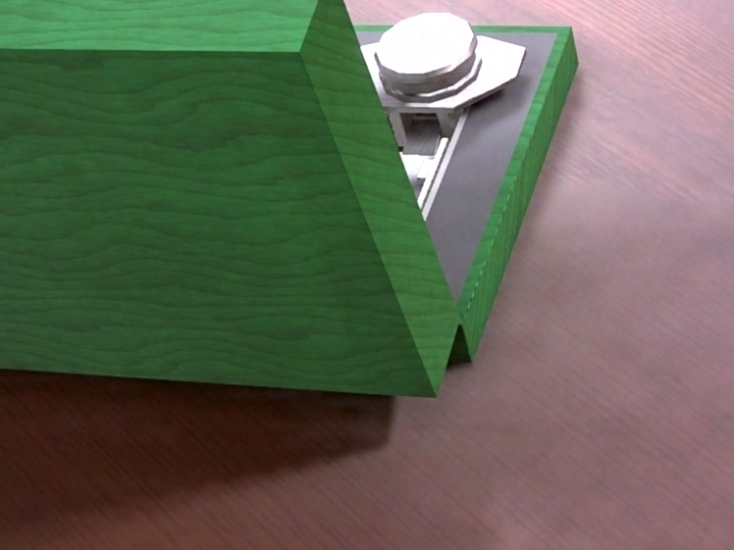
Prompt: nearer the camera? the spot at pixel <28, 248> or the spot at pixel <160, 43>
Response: Between the spot at pixel <28, 248> and the spot at pixel <160, 43>, the one that comes first in depth is the spot at pixel <160, 43>.

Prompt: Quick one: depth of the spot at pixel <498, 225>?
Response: The spot at pixel <498, 225> appears at a camera distance of 64.6 cm.

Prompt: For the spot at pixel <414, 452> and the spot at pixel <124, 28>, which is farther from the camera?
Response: Looking at the spot at pixel <414, 452> and the spot at pixel <124, 28>, the one further back is the spot at pixel <414, 452>.

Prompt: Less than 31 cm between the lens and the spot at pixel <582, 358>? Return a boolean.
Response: False

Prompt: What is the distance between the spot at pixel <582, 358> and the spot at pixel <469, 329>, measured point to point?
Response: distance from the spot at pixel <582, 358> to the spot at pixel <469, 329> is roughly 3.3 cm

